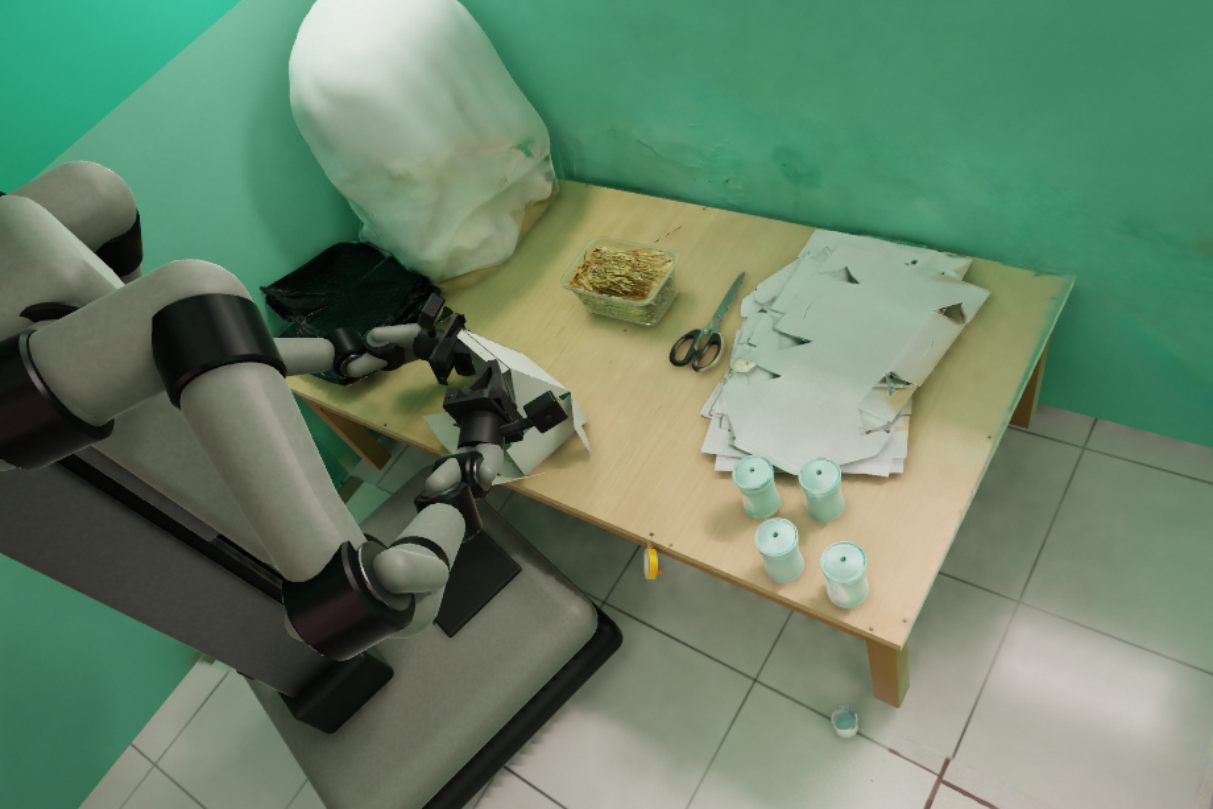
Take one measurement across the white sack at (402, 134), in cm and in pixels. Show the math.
Actual span ≈ 33.5 cm
Edges: (332, 182), (504, 67)
Apparent span = sqrt((504 - 332)^2 + (182 - 67)^2) = 207 px
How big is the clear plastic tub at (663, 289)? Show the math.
Actual span ≈ 18.3 cm
Edges: (569, 266), (677, 292)
Apparent span = sqrt((677 - 569)^2 + (292 - 266)^2) = 111 px
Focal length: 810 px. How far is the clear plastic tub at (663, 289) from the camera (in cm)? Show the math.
Depth = focal length * actual span / apparent span = 810 * 18.3 / 111 = 133.5 cm
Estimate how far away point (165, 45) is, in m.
1.202
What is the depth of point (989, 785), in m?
1.121
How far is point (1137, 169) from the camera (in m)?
0.983
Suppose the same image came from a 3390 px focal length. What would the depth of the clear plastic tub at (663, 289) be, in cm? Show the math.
Depth = focal length * actual span / apparent span = 3390 * 18.3 / 111 = 558.9 cm
